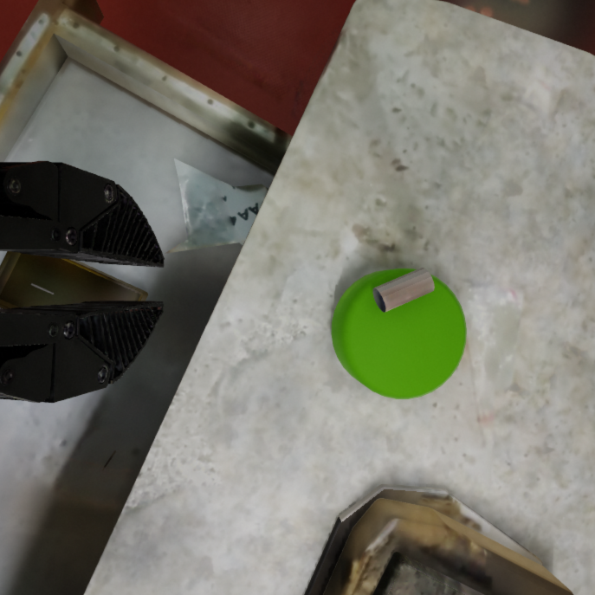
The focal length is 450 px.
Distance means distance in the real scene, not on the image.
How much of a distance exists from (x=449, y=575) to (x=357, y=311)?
130mm

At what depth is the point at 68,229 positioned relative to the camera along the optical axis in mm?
127

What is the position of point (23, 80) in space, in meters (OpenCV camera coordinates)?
(-0.237, -0.188, 0.382)

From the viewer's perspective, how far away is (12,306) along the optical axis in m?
0.405

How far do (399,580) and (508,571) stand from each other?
0.060m

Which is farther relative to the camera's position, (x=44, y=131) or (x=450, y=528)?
(x=44, y=131)

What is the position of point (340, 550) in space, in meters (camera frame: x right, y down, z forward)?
(0.022, 0.128, 0.231)

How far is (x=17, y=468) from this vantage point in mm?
420

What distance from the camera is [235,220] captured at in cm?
44.3

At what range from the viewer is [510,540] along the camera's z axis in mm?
244

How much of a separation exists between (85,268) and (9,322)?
32.0 centimetres

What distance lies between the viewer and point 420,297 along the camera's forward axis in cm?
20.9

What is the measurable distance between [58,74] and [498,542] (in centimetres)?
50.6

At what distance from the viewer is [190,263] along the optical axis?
1.442 feet

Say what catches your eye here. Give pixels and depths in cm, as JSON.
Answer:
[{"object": "pale lettered wrapper", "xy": [204, 210], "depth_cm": 43.8}, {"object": "long angular slab", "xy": [380, 531], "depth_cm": 21.0}]

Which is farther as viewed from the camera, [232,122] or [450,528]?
[232,122]

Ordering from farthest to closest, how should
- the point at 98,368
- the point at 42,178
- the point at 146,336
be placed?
the point at 146,336, the point at 98,368, the point at 42,178

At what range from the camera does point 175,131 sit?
43.4 cm
